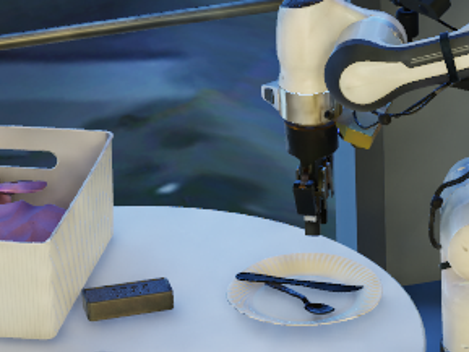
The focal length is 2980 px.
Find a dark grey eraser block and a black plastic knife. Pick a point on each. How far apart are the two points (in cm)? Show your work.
Dark grey eraser block: at (111, 302), depth ≈ 426.7 cm
Black plastic knife: at (327, 284), depth ≈ 431.6 cm
Difference across the image ≈ 31.1 cm
Depth difference = 431.6 - 426.7 = 4.9 cm
Straight-line distance = √(difference across the image² + depth difference²) = √(31.1² + 4.9²) = 31.5 cm
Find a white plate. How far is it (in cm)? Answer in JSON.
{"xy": [336, 270], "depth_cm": 436.3}
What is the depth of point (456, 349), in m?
4.185
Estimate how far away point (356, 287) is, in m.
4.307
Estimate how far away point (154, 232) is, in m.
4.521
